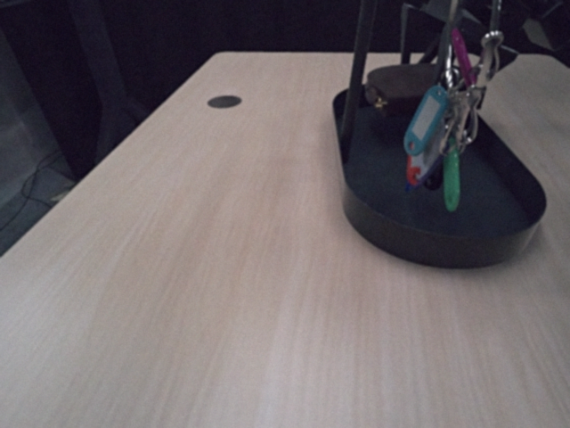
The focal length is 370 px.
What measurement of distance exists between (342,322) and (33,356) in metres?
0.184

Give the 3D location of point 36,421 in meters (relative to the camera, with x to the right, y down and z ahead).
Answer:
(-0.126, 0.105, 0.189)

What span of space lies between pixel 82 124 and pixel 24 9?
1.481 ft

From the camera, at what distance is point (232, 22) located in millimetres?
1591

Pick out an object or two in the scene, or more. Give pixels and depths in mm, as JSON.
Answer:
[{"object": "metal key ring", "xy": [439, 160], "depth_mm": 246}]

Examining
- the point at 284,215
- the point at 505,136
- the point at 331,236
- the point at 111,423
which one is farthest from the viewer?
the point at 505,136

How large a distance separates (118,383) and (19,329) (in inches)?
3.29

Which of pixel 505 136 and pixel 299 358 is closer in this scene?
pixel 299 358

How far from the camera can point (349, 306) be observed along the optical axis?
0.239 meters

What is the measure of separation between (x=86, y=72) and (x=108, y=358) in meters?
1.744

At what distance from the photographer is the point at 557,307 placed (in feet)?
0.765

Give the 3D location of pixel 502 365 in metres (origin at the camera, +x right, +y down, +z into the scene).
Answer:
(0.120, 0.083, 0.204)

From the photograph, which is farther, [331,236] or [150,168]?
[150,168]

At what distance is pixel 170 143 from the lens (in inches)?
16.83

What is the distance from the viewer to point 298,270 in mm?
265

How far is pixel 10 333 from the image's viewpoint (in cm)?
23.0

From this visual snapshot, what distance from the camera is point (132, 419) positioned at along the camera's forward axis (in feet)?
0.617

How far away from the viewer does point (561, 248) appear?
0.898ft
